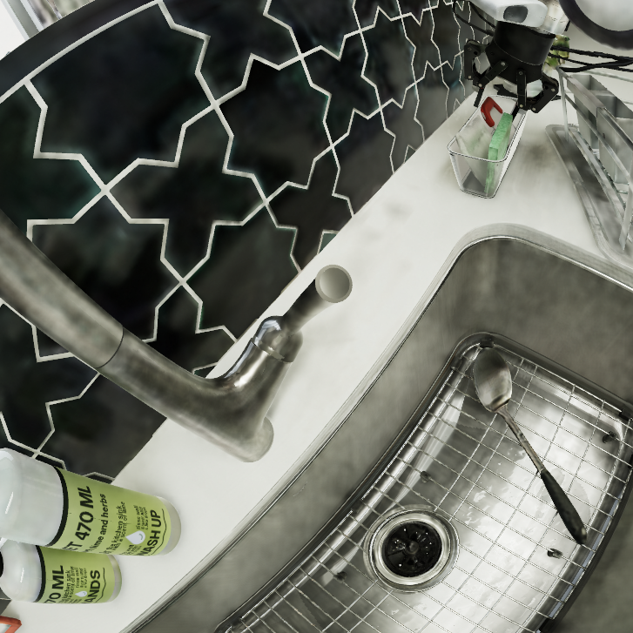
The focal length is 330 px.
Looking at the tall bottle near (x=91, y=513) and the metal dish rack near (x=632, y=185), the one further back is the metal dish rack.
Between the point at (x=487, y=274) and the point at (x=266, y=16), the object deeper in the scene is the point at (x=487, y=274).
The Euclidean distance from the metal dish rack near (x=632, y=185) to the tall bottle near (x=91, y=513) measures 53 centimetres.
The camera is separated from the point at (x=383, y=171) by 42 centimetres.
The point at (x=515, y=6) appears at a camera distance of 18 centimetres.
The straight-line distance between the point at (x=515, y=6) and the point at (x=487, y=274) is 33 centimetres.
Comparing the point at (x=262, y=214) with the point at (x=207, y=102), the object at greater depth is the point at (x=262, y=214).
